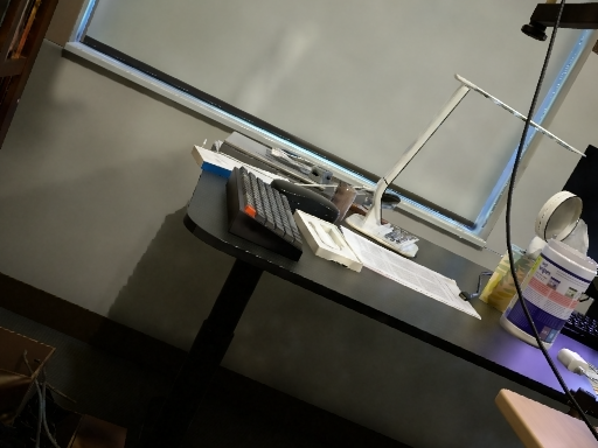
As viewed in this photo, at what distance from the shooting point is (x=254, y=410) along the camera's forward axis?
2184 millimetres

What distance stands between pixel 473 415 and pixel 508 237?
163.0 centimetres

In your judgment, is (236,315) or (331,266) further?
(236,315)

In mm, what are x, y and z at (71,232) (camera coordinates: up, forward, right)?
(-25, 2034, -639)

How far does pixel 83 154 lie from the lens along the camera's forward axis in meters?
1.979

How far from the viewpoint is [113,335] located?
210.8cm

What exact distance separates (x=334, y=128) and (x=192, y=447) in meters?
0.946

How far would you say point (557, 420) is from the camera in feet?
3.167

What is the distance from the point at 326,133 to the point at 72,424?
1036mm

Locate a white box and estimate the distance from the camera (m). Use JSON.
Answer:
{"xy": [339, 249], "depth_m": 1.328}

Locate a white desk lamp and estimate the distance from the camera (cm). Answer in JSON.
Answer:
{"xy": [410, 152], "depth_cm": 164.8}

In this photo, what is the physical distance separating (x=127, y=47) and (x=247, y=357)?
95.0cm

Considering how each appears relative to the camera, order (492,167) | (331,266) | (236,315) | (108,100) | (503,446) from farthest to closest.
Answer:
1. (503,446)
2. (492,167)
3. (108,100)
4. (236,315)
5. (331,266)

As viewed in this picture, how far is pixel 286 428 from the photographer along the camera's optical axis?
219.6cm

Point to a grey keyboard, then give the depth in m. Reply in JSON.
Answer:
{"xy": [272, 228], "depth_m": 1.157}

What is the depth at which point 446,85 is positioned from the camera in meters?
2.027

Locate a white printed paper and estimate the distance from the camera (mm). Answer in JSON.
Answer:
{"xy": [443, 293], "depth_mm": 1451}

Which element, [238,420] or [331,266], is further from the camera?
[238,420]

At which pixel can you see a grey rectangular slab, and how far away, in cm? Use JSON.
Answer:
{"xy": [244, 147], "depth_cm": 169.2}

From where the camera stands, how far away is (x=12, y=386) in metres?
1.255

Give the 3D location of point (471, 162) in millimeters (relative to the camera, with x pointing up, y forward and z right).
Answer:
(177, 2085, 497)

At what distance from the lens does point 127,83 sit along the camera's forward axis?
76.16 inches
